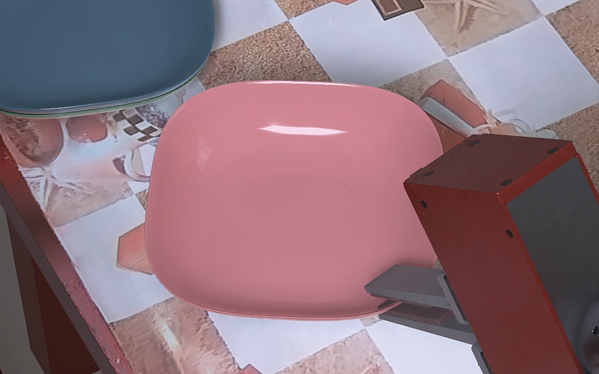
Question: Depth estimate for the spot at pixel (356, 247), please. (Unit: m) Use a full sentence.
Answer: Seen from the camera, the spot at pixel (356, 247) lies at a depth of 1.184 m.

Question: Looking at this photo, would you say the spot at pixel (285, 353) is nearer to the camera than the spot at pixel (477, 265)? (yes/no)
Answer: no

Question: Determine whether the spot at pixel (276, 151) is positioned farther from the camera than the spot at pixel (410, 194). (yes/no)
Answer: yes

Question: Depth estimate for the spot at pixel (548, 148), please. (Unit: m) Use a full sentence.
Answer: From where the picture was taken, the spot at pixel (548, 148) is about 0.973 m away.

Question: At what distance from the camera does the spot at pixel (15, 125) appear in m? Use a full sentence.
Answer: Seen from the camera, the spot at pixel (15, 125) lies at a depth of 1.316 m.

